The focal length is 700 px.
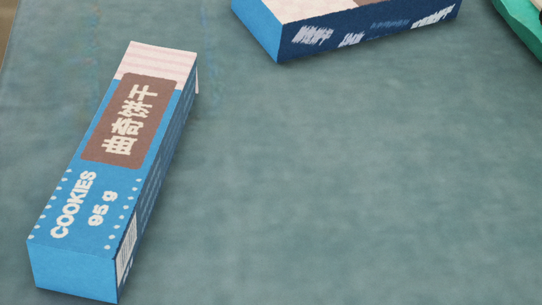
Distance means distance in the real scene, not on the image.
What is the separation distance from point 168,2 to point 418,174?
30.4cm

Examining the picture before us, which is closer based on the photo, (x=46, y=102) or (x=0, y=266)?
(x=0, y=266)

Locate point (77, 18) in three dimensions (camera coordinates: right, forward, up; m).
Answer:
(-0.180, 0.652, 0.125)

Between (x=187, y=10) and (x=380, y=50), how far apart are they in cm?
19.1

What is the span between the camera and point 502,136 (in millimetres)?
597

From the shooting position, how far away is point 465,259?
0.496 m

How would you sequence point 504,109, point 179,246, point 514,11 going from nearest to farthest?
1. point 179,246
2. point 504,109
3. point 514,11

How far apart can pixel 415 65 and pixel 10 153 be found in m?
0.367

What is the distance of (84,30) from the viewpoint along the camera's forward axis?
63.9 centimetres

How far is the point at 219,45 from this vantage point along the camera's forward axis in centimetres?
64.5

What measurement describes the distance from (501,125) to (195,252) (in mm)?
300

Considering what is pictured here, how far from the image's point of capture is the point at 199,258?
470 mm

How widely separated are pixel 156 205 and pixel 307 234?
110 millimetres

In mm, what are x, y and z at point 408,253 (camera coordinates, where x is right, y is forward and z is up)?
(97, 494, -71)

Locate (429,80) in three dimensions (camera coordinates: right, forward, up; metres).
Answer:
(0.146, 0.643, 0.066)

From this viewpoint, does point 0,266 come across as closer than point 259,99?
Yes

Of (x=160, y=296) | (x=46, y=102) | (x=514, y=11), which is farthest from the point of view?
(x=514, y=11)

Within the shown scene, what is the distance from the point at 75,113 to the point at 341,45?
25.6 centimetres

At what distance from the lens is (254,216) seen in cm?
50.2

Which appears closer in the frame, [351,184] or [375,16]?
[351,184]

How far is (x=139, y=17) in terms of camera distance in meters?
0.664

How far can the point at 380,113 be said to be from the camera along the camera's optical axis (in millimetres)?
602

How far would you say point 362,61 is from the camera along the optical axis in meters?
0.653
